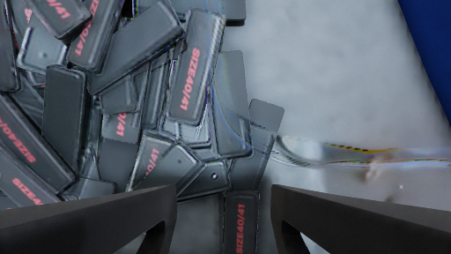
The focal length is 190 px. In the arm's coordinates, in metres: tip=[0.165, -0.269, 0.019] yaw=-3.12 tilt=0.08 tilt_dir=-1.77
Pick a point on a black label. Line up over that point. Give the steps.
Black label: at (236, 232)
Where the gripper would land: (223, 165)
Offset right in the image ≈ 0.009 m
Offset up in the image ≈ -0.046 m
Image right, in the arm's axes = (cos(yaw), sin(yaw)) = (cos(-3.12), sin(-3.12)) = (-1.000, -0.022)
Image up, in the arm's axes = (-sin(yaw), cos(yaw)) = (0.022, -1.000)
Move = offset right × image right + offset up × image up = 0.009 × (-1.000, -0.022) + (-0.046) × (0.022, -1.000) = (-0.010, 0.046) m
New position = tip + move = (0.165, -0.269) + (-0.010, 0.046) = (0.155, -0.223) m
Length of the move = √((-0.010)² + 0.046²) = 0.047 m
Lined up already (within 0.02 m)? 0.047 ≥ 0.02, so no
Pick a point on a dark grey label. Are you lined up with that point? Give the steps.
Dark grey label: at (119, 97)
Where the gripper would land: (223, 165)
Offset right in the image ≈ -0.061 m
Offset up in the image ≈ 0.043 m
Image right, in the arm's axes = (cos(yaw), sin(yaw)) = (cos(-3.12), sin(-3.12)) = (-1.000, -0.022)
Image up, in the arm's axes = (-sin(yaw), cos(yaw)) = (0.022, -1.000)
Move = offset right × image right + offset up × image up = -0.061 × (-1.000, -0.022) + 0.043 × (0.022, -1.000) = (0.062, -0.042) m
New position = tip + move = (0.165, -0.269) + (0.062, -0.042) = (0.227, -0.311) m
Length of the move = √(0.062² + (-0.042)²) = 0.075 m
Lined up (within 0.02 m)? 0.075 ≥ 0.02, so no
